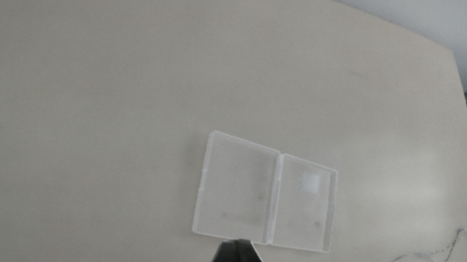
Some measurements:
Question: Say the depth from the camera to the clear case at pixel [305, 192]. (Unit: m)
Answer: 0.405 meters

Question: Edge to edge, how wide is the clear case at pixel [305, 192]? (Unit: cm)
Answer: 11.1 centimeters

